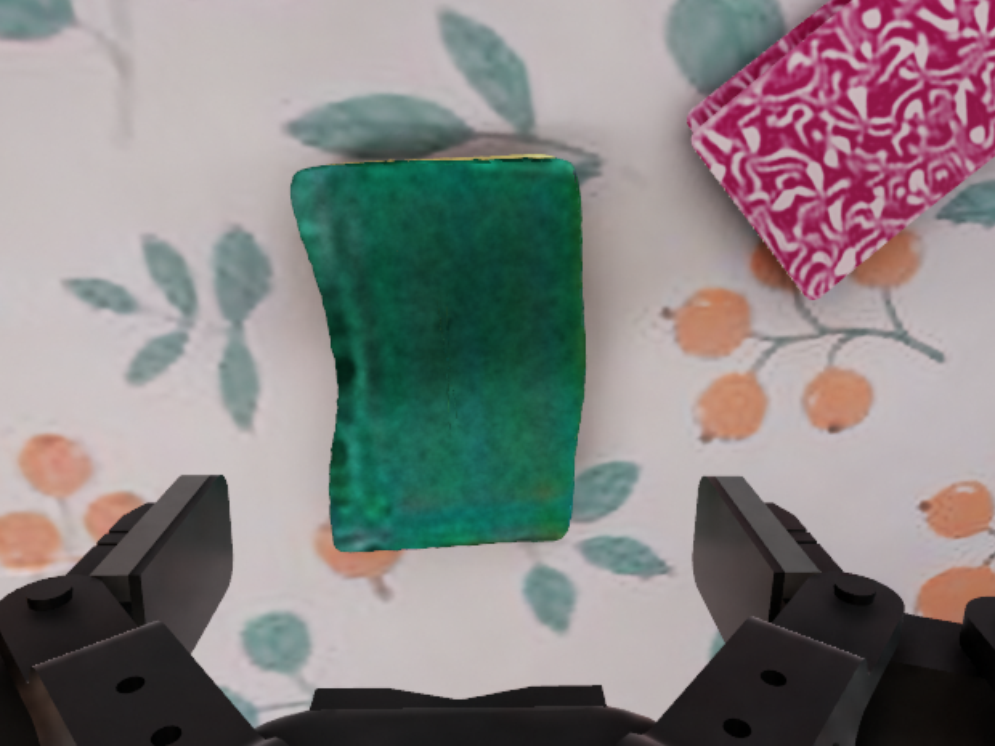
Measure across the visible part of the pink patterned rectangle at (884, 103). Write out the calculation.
Physical size ≈ 5.7 cm
Opposite edges: (821, 25), (952, 189)
Apparent size = √((952 − 821)² + (189 − 25)²) = 210 px
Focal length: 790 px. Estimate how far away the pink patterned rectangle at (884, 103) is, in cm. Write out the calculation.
Distance from the camera = focal length × physical size ÷ apparent size = 790 × 5.7 ÷ 210 = 21.4 cm
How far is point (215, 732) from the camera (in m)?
0.07
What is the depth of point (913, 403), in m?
0.23
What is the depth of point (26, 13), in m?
0.20
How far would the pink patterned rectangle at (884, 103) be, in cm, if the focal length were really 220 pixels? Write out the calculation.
Distance from the camera = focal length × physical size ÷ apparent size = 220 × 5.7 ÷ 210 = 6.0 cm
